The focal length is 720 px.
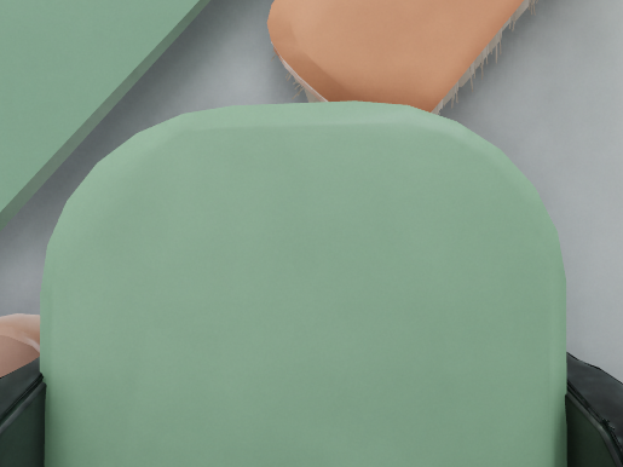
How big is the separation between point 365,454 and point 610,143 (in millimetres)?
91

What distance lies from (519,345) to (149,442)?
0.05 meters

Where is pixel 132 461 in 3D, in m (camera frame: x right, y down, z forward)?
(-0.024, 0.031, 0.097)

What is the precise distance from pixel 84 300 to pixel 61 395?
0.01m

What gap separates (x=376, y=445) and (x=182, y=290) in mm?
33

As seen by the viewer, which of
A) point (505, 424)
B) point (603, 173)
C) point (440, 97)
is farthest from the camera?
point (603, 173)

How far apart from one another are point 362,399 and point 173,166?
4.0 cm

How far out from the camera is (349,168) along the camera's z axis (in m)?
0.10

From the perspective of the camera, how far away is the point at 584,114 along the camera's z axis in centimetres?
14.9

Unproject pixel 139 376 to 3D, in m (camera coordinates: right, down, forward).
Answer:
(-0.023, 0.019, 0.097)

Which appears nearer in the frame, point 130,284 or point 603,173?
point 130,284

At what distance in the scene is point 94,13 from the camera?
0.426 feet

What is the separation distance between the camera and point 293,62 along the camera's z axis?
124 millimetres

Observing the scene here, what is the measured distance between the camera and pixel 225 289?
0.10 m

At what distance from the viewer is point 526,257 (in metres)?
0.09

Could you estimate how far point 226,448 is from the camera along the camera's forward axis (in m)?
0.10

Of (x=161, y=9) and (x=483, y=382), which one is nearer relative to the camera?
(x=483, y=382)

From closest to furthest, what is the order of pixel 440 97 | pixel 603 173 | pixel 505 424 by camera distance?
pixel 505 424, pixel 440 97, pixel 603 173

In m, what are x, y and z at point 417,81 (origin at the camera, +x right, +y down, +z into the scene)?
(0.018, -0.026, 0.122)

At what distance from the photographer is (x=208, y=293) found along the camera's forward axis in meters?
0.10

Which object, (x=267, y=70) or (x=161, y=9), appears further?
(x=267, y=70)

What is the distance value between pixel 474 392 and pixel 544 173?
0.230ft

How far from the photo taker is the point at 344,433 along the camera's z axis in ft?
0.31
